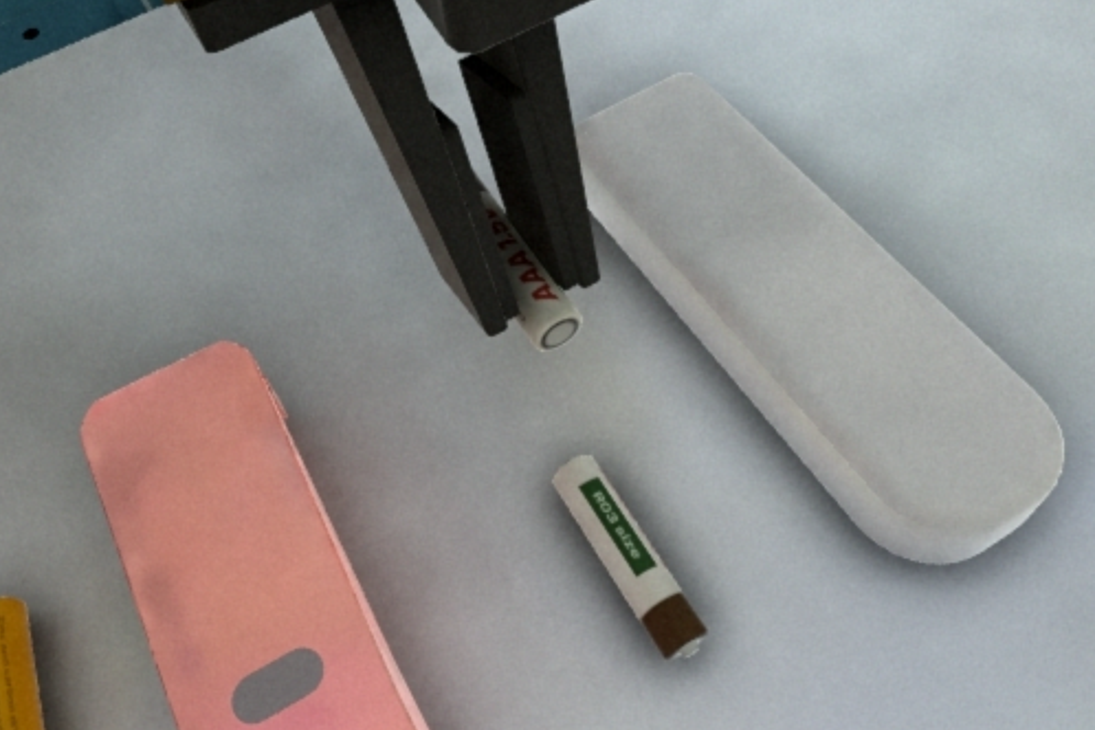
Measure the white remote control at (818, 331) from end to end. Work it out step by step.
Physical size: about 12.9 cm
Edges: (599, 112), (1015, 528)
Apparent size = sqrt((1015 - 599)^2 + (528 - 112)^2) = 588 px
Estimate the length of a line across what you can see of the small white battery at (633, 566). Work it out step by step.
Physical size: about 4.5 cm
Edges: (565, 462), (692, 654)
Apparent size = sqrt((692 - 565)^2 + (654 - 462)^2) = 230 px
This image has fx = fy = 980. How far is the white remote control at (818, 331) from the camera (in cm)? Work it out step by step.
Distance = focal length * physical size / apparent size = 980 * 12.9 / 588 = 21.5 cm
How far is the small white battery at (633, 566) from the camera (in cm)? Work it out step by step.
Distance = focal length * physical size / apparent size = 980 * 4.5 / 230 = 19.2 cm
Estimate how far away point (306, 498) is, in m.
0.179
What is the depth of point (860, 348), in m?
0.201
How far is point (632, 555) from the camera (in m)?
0.194
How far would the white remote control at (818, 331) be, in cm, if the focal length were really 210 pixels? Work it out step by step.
Distance = focal length * physical size / apparent size = 210 * 12.9 / 588 = 4.6 cm
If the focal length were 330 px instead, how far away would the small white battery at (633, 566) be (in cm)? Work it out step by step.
Distance = focal length * physical size / apparent size = 330 * 4.5 / 230 = 6.5 cm
